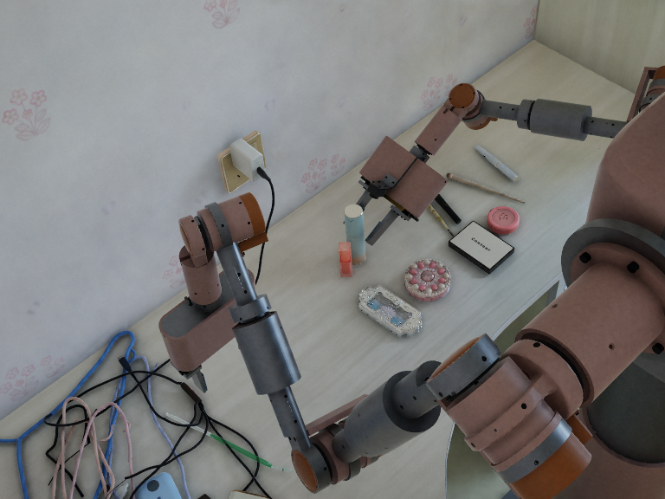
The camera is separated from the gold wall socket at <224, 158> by 149 centimeters.
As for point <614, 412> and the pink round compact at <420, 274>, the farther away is the pink round compact at <420, 274>.
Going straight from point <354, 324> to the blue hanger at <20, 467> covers 59 centimeters.
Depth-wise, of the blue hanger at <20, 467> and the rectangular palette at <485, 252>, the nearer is the blue hanger.
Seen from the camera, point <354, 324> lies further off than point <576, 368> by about 73 centimeters.
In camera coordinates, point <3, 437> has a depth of 146 centimeters.
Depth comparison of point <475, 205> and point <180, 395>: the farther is point <475, 205>.
